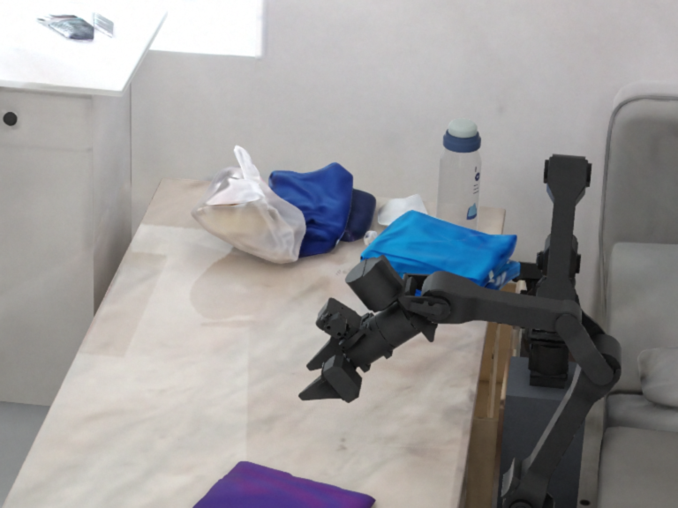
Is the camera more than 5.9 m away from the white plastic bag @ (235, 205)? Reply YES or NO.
NO
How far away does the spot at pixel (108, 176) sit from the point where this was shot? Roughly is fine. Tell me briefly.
I'd estimate 4.6 m.
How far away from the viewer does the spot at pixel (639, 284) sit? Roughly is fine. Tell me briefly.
4.5 m.
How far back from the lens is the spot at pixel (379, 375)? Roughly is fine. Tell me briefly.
The camera is 4.0 m from the spot at pixel (379, 375).
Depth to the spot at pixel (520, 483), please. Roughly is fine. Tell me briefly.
It's 3.4 m away.
